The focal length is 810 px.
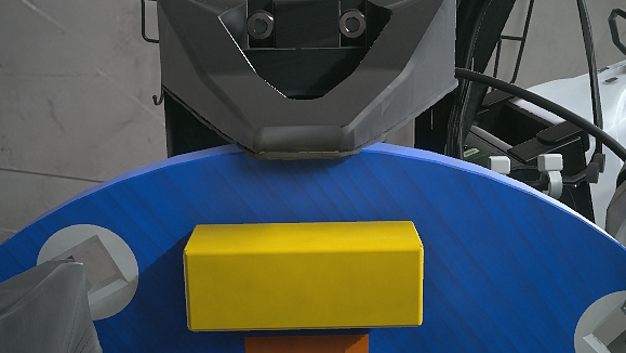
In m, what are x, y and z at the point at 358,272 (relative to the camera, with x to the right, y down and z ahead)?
(0.006, 0.014, 0.114)

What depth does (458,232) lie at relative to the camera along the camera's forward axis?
126mm

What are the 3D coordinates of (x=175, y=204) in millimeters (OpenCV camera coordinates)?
(-21, 4, 125)

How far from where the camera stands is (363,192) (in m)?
0.125

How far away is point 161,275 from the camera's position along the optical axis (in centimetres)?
12.7

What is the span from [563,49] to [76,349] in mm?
670

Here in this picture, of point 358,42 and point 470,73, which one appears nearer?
point 358,42

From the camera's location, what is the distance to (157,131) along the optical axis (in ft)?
2.603

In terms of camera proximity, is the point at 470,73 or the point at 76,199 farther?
the point at 470,73

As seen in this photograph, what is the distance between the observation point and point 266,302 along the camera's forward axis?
115 mm

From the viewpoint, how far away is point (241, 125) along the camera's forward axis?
4.89 inches

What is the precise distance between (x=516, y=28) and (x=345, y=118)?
0.621 meters

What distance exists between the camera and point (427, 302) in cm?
12.9

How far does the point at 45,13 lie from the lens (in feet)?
2.530

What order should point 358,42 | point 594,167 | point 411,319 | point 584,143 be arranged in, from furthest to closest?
point 584,143 → point 594,167 → point 358,42 → point 411,319

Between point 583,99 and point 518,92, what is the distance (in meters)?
0.090

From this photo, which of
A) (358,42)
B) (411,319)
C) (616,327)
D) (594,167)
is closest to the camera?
(411,319)

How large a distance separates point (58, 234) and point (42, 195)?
2.450ft

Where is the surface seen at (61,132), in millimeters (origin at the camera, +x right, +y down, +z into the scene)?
(-251, -43, 808)

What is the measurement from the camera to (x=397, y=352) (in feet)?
0.428

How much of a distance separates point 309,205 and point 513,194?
0.032m

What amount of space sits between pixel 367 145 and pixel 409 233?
0.052 feet

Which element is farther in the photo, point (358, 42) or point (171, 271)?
point (358, 42)
